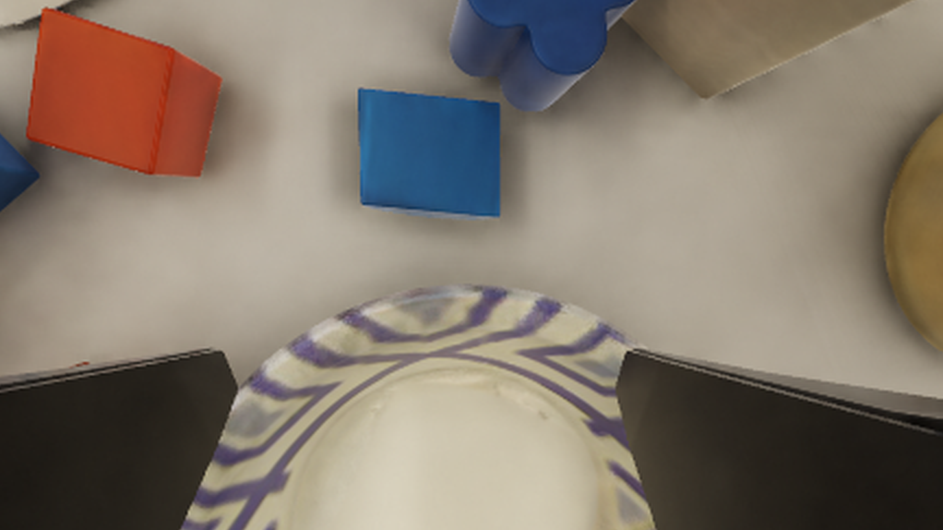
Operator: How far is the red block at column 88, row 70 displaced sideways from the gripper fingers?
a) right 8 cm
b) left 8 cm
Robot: b)
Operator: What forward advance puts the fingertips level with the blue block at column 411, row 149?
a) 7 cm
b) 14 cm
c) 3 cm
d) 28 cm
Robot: a)
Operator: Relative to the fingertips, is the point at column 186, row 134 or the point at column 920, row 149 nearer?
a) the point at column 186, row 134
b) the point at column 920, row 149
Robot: a)
